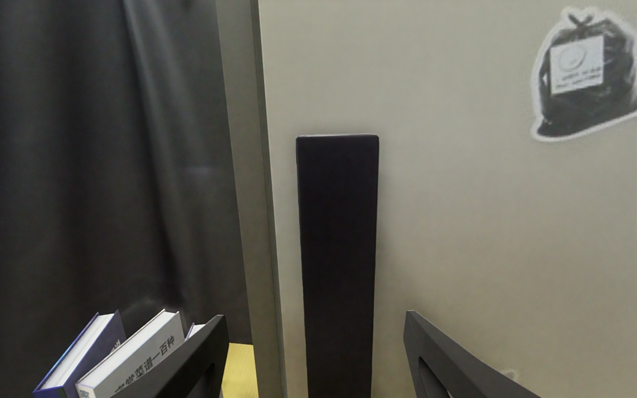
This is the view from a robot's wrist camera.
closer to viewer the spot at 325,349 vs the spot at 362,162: The spot at 362,162.
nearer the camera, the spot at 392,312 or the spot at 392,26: The spot at 392,26.
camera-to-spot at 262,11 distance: 12 cm.
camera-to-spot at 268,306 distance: 16 cm.
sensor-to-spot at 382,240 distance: 14 cm.
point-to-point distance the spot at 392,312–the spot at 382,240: 4 cm.
